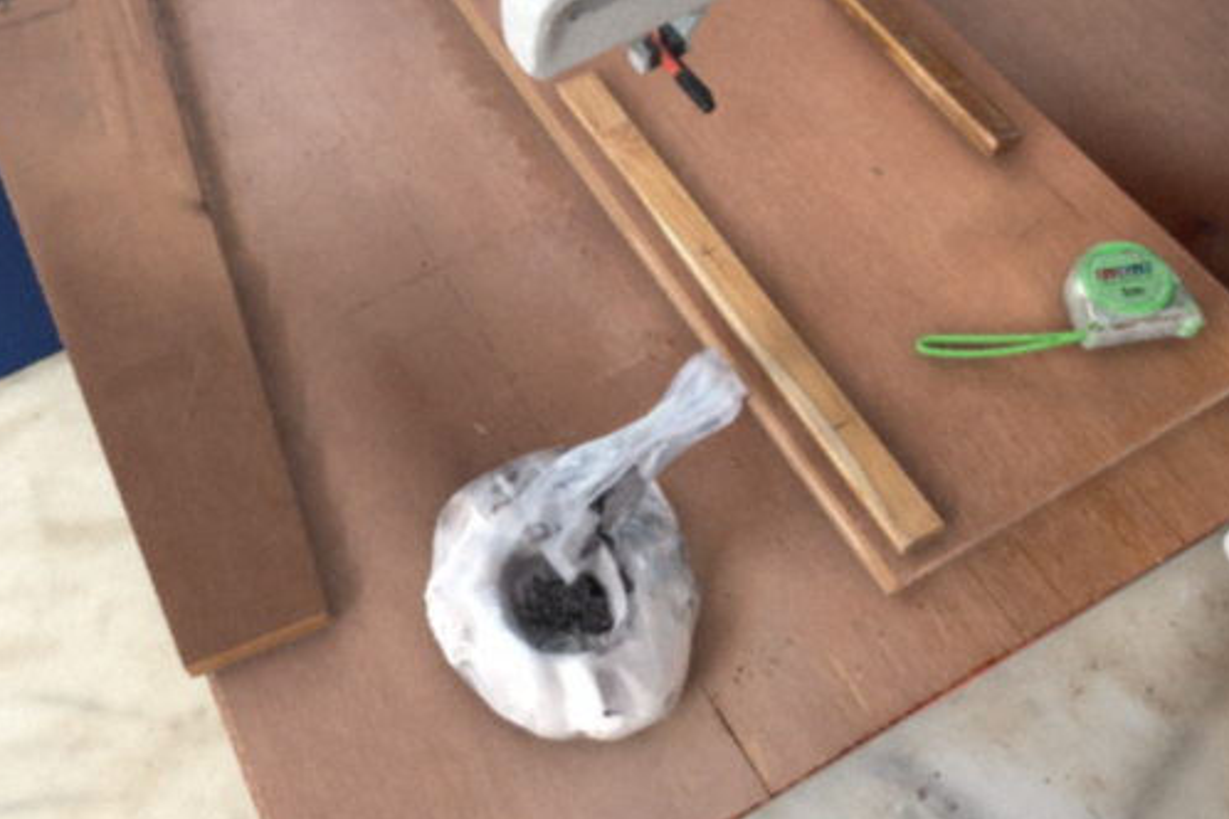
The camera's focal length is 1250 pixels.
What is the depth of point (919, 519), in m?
0.734
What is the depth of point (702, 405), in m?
0.737
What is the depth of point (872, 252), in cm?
85.4
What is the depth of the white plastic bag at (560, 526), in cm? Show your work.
Physical span ~ 15.1 cm
Edges: (449, 501), (685, 554)
Span in the image = sqrt((685 - 449)**2 + (554 - 501)**2) = 242 px
Depth = focal length * physical span / span in the image = 1250 * 15.1 / 242 = 78.0 cm
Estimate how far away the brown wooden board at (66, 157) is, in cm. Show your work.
Physical span ~ 15.0 cm
Edges: (2, 181), (185, 114)
Span in the image = sqrt((185 - 2)**2 + (181 - 114)**2) = 195 px
Depth = focal length * physical span / span in the image = 1250 * 15.0 / 195 = 96.2 cm
